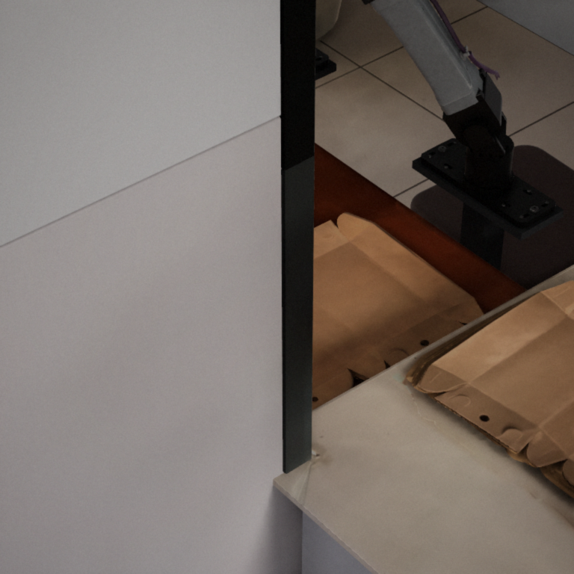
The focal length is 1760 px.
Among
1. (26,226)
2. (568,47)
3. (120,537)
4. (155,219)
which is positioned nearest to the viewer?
(26,226)

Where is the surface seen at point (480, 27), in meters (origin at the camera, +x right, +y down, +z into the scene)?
(0.444, -0.595, 4.042)

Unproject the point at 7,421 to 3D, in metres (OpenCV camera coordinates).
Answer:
(-0.255, 0.122, 1.606)

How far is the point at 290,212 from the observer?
5.607 ft

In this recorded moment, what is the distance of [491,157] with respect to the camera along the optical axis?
231.2cm

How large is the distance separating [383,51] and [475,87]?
171.9cm

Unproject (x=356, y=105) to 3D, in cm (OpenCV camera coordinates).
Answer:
(15.0, -39.0, 380.0)

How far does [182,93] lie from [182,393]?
352 mm

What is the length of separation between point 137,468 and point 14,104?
489mm

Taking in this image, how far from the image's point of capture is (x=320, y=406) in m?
2.031

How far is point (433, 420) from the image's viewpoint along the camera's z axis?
79.17 inches

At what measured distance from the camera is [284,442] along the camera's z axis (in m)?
1.913

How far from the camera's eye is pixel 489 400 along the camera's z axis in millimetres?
2009

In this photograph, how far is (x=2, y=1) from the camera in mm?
1354

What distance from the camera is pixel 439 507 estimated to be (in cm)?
190.8

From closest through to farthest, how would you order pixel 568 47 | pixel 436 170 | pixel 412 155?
pixel 436 170
pixel 412 155
pixel 568 47

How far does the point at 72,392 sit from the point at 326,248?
2.334ft

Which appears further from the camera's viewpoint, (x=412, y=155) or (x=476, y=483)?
(x=412, y=155)

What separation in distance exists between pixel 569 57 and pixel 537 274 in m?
1.415

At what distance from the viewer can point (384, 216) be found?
93.15 inches

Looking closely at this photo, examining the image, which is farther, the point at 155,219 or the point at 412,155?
the point at 412,155

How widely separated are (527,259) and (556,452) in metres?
0.765

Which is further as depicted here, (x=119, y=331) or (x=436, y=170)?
(x=436, y=170)
